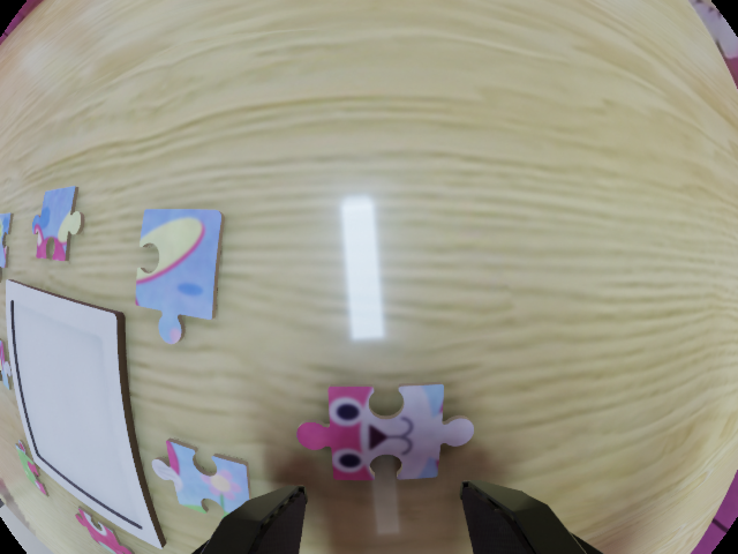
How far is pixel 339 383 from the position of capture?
0.08m

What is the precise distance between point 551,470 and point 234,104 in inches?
6.27

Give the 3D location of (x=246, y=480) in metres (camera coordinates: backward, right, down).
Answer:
(-0.074, -0.038, 0.063)

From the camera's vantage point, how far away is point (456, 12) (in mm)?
77

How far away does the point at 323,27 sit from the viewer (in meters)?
0.08

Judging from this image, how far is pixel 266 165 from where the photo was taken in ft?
0.25

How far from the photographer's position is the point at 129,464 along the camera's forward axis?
7.2 cm

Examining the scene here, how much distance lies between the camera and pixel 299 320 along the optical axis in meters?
0.08

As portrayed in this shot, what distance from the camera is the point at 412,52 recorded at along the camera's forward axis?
0.08 m

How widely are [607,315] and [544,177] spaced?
0.05 meters

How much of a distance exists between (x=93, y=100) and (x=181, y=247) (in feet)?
0.33

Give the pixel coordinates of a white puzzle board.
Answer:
(76, 394)

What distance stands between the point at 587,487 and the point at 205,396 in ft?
0.46

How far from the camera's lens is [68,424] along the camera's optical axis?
75mm

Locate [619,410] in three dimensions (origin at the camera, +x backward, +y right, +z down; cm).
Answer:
(-7.6, 9.1, 4.8)
